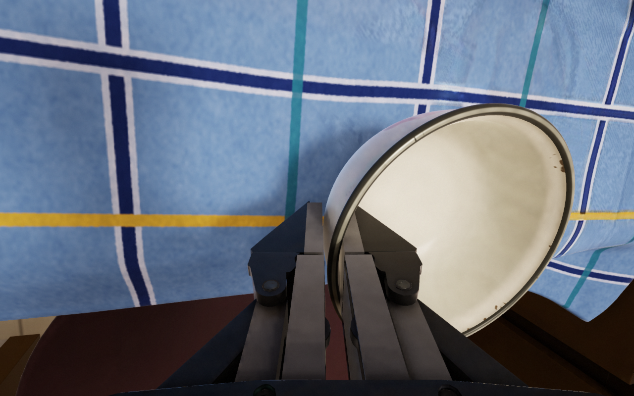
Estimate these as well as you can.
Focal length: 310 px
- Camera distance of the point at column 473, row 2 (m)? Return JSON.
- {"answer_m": 0.179}
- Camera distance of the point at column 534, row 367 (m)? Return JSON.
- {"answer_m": 0.443}
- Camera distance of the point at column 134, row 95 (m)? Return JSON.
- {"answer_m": 0.137}
